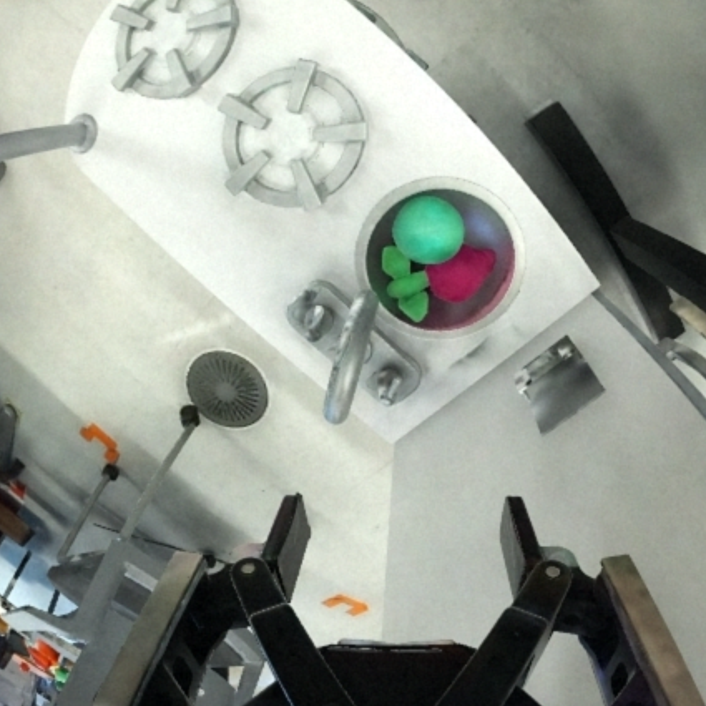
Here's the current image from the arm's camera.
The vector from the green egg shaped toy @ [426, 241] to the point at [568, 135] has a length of 52.5 cm.
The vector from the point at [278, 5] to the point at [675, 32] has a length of 80.0 cm.
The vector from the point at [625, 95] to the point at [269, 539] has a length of 92.5 cm.
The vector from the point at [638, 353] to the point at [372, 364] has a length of 25.6 cm.
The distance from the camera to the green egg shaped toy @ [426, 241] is 36.8 cm.
